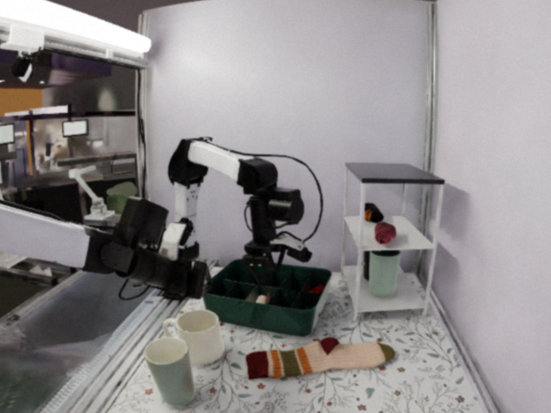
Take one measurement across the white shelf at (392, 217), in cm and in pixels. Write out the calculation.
Real size ≈ 40.5 cm
Edge pixels: (389, 310), (395, 163)
Size in pixels = sqrt((395 - 389)^2 + (310 - 163)^2) = 147 px
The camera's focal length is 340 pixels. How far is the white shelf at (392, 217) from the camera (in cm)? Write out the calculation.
Depth = focal length * real size / size in pixels = 340 * 40.5 / 147 = 93.7 cm
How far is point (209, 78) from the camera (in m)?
1.078
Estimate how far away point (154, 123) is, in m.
1.119
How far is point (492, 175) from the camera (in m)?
0.676
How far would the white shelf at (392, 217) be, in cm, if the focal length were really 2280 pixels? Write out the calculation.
Depth = focal length * real size / size in pixels = 2280 * 40.5 / 147 = 628.2 cm
